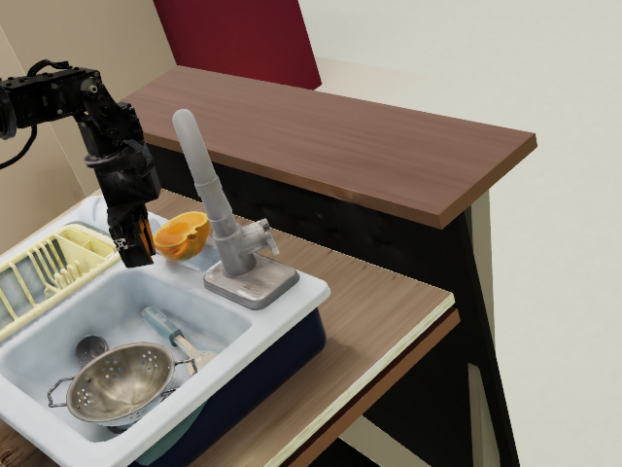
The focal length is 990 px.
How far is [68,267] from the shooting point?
40.88 inches

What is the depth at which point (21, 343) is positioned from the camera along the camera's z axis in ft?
3.08

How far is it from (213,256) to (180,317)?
6.9 cm

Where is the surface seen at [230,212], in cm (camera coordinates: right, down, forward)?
(-7.2, -1.9, 88.7)

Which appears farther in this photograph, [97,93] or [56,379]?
[56,379]

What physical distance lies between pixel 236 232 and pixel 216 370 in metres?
0.14

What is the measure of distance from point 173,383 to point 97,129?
0.802ft

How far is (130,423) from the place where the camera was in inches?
34.37

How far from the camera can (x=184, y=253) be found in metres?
0.95

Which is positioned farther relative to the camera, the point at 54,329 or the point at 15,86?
the point at 54,329

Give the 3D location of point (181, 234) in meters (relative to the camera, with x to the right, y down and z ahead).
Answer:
(-0.126, 0.001, 0.962)

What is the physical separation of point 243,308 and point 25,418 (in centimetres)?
20.6

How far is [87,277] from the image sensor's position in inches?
38.72

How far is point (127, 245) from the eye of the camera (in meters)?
0.86

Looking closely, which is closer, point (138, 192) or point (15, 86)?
point (15, 86)

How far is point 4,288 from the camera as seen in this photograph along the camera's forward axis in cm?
106.9

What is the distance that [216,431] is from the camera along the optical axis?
851mm
